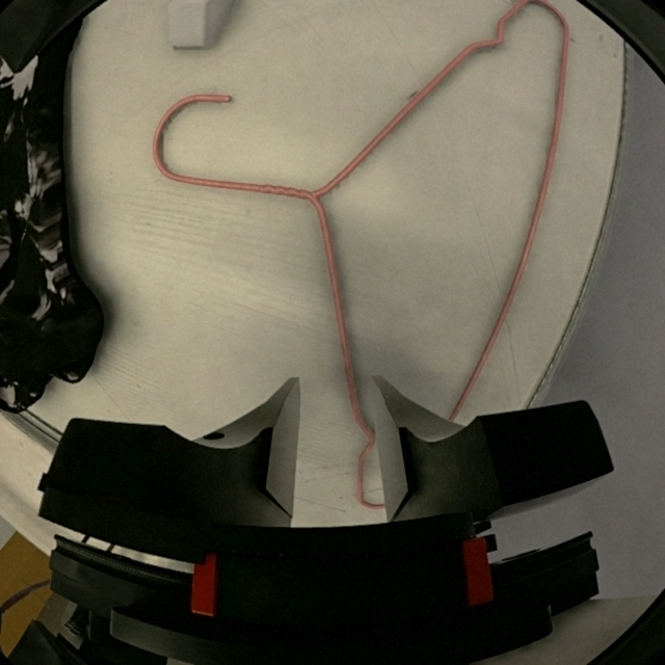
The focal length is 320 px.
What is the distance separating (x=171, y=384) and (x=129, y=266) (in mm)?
84

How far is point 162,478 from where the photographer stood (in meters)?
0.04

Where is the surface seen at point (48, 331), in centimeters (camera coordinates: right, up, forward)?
(-16.6, 0.0, 13.3)

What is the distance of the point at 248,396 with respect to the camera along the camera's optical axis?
0.20 m

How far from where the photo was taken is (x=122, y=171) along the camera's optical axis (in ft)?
0.49

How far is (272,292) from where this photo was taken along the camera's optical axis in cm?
17.3

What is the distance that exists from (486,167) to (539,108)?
0.06 meters

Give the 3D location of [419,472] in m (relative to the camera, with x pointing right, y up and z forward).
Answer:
(0.020, -0.033, 0.068)

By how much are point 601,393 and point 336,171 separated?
22.6 centimetres

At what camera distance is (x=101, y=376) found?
199 millimetres

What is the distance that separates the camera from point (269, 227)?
0.16 meters

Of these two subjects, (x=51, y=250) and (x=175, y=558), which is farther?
(x=51, y=250)

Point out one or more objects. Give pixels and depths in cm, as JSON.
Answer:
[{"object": "pink hanger", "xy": [363, 155], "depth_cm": 14.3}]

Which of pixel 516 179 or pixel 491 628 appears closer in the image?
pixel 491 628

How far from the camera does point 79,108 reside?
0.437 feet

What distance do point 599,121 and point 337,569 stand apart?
0.26m

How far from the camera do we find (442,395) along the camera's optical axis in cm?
18.9
